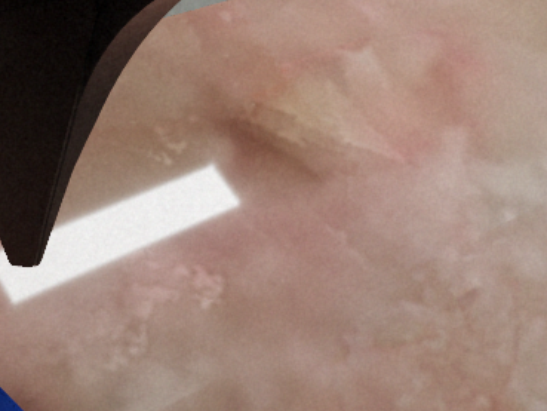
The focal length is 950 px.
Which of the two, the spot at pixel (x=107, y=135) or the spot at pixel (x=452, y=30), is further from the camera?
the spot at pixel (x=452, y=30)
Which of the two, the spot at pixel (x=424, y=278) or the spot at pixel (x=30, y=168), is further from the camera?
the spot at pixel (x=424, y=278)
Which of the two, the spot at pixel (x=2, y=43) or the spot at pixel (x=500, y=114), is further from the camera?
the spot at pixel (x=500, y=114)
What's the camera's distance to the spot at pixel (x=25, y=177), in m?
0.249 m
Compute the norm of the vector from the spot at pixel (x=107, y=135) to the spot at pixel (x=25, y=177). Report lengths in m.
0.122 m
